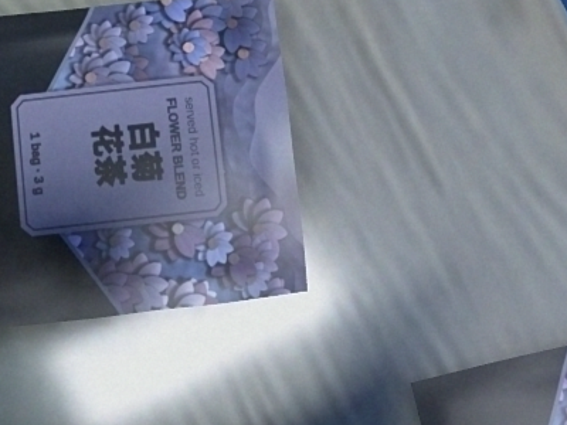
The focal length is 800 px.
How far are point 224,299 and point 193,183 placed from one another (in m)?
0.03

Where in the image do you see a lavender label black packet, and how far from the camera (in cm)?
(179,121), 19.8 cm

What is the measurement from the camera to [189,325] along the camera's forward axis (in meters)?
0.20

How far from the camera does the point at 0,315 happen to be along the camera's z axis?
0.19m

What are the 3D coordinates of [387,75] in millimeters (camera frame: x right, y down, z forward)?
(27, -36, 214)

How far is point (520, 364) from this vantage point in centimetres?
21.0

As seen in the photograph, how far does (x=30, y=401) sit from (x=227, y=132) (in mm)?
83

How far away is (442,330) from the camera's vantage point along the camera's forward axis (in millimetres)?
210

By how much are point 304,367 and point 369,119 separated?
6.6 centimetres

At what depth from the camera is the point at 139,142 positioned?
0.20 metres

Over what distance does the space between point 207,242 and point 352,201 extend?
40mm

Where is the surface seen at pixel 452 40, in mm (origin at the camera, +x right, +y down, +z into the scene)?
(45, -46, 217)

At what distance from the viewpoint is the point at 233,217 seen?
0.650 feet

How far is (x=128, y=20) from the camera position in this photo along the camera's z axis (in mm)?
202

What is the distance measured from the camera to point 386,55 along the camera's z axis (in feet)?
0.70
